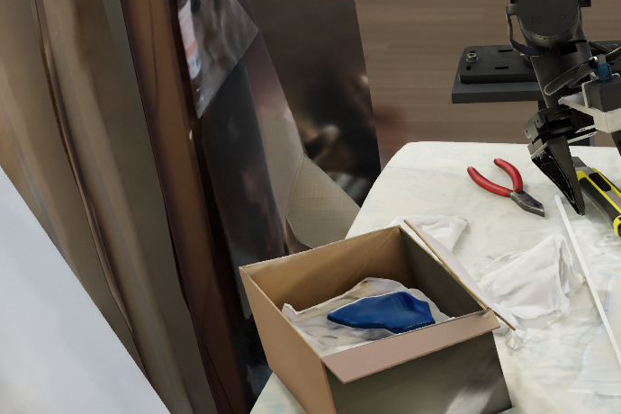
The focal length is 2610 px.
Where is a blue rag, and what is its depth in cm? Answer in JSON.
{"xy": [400, 303], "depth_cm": 224.2}
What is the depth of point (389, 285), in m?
2.286
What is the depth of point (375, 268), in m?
2.304
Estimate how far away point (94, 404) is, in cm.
297.7
